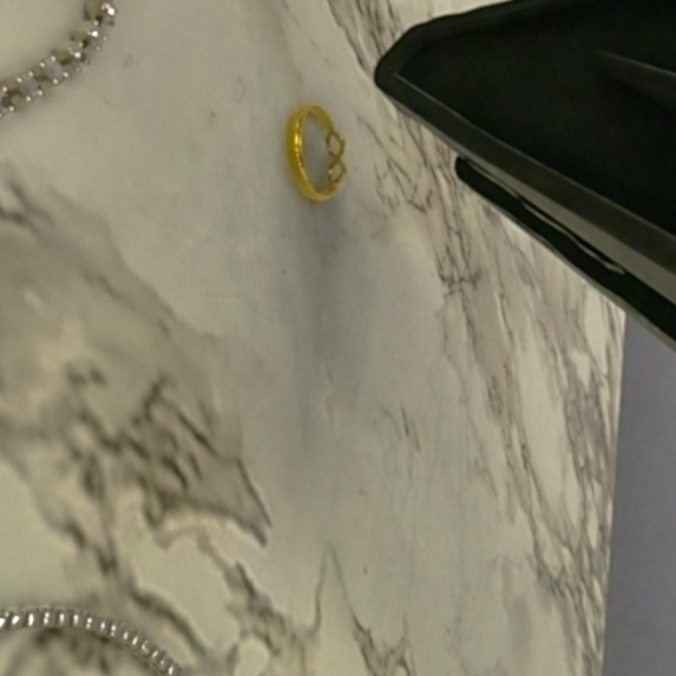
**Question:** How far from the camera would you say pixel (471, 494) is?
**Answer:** 0.250 metres

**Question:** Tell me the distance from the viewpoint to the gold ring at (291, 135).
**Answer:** 0.164 metres

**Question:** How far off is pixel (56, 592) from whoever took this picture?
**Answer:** 0.111 metres

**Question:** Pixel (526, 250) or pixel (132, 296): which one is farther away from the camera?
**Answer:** pixel (526, 250)

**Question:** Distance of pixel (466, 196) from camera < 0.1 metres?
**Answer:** no

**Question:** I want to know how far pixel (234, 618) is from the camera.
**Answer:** 0.144 metres

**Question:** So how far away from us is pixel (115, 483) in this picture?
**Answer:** 0.121 metres

